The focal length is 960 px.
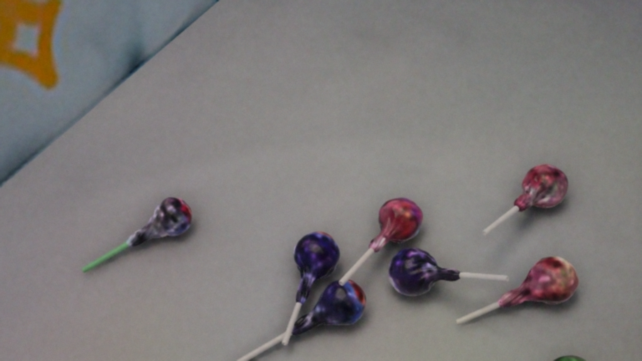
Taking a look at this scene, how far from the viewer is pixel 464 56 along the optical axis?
0.70 meters

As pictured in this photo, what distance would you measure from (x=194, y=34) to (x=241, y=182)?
15.7 cm

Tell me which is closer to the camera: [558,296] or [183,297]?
[558,296]

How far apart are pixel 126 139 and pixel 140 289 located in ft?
0.42

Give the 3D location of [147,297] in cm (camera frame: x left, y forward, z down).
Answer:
(10.4, 57.9, 7.0)

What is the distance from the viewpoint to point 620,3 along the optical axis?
0.72 metres

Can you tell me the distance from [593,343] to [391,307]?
0.377 feet

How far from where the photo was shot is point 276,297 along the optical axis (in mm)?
572

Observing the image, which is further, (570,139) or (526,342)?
(570,139)

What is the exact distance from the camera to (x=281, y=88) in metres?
0.69

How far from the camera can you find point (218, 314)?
56.7cm

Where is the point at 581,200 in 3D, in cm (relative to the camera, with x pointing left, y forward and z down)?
(-16.3, 60.3, 1.2)

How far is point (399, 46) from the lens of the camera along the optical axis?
70.8cm

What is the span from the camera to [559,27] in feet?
2.32

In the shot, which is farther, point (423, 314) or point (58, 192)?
point (58, 192)

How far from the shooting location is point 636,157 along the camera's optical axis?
622 millimetres

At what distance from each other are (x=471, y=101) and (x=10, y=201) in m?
0.32
